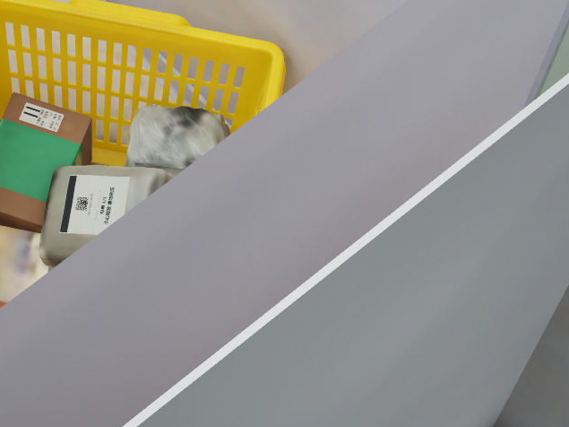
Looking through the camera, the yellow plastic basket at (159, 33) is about 2.09m away.
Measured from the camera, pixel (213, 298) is 1.49m away.
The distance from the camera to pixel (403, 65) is 1.39m.
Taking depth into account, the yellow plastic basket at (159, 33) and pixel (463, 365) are 0.51m apart.
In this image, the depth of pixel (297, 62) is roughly 2.09m.
